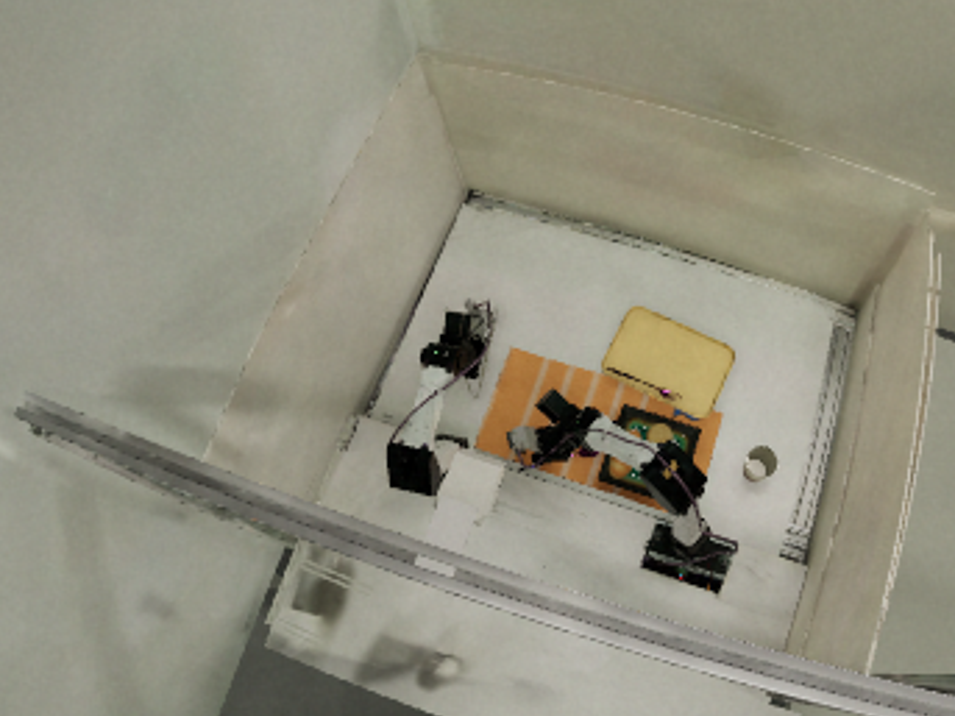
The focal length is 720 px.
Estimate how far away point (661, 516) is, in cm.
167.6
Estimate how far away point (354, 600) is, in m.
1.73
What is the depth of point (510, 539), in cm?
172.1
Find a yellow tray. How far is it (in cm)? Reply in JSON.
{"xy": [680, 349], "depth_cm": 179.6}
